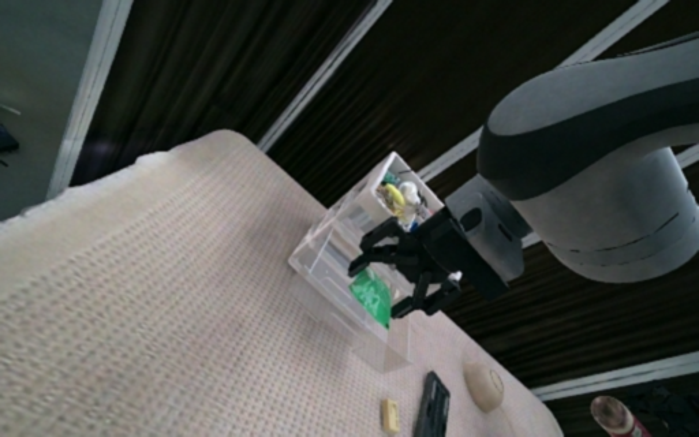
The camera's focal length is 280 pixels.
> Tell me how far it is between the black folded laptop stand at column 433, row 387 and the green packet at column 367, row 286. I need it in cm. Number only.
34
> Give the depth of the black folded laptop stand at column 433, row 387 relative to the camera. I need it in cm. Number only.
56
> how far between the yellow eraser at column 388, row 407 and the surface at column 376, row 210
I need it in cm. Number only.
32
> Can you measure the surface at column 512, row 337 to the red bottle at column 620, row 425 in cm? Number only.
67
